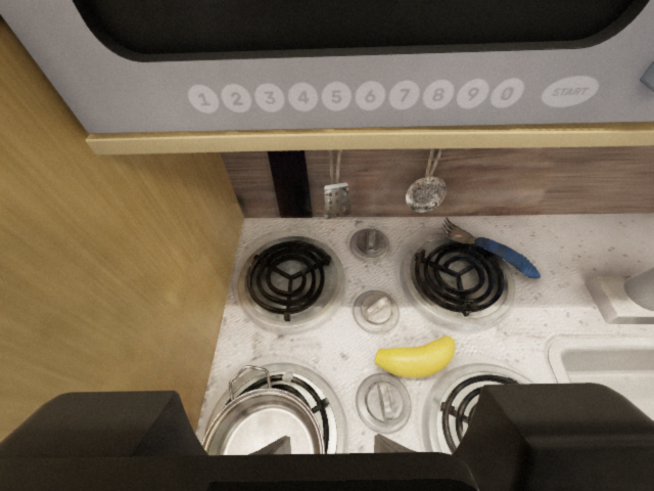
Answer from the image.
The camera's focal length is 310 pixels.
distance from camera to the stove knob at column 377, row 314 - 347 mm
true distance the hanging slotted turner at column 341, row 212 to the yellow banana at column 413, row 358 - 178 mm
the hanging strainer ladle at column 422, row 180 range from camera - 355 mm
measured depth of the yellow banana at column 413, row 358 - 299 mm
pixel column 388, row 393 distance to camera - 292 mm
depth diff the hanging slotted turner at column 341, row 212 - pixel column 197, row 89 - 225 mm
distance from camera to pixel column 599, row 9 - 126 mm
